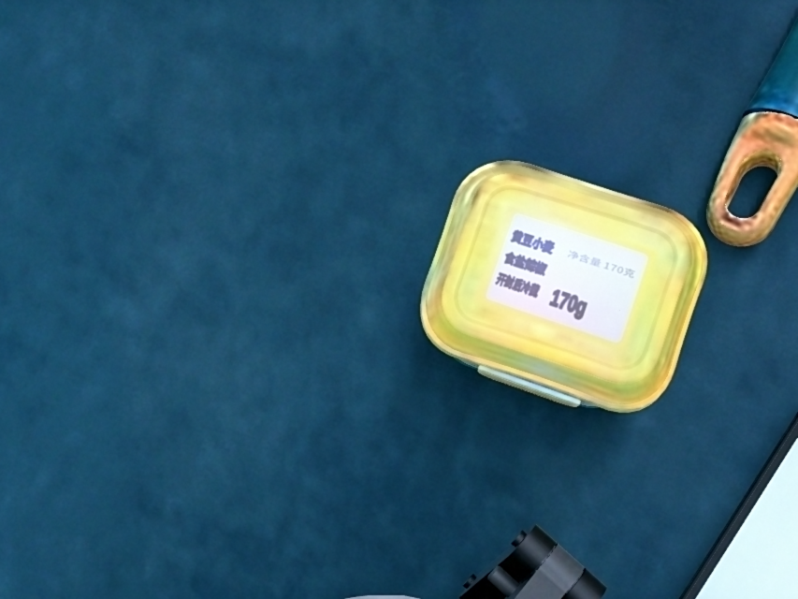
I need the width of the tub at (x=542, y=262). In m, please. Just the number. 0.089
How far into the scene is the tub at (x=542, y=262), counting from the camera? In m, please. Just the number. 0.359
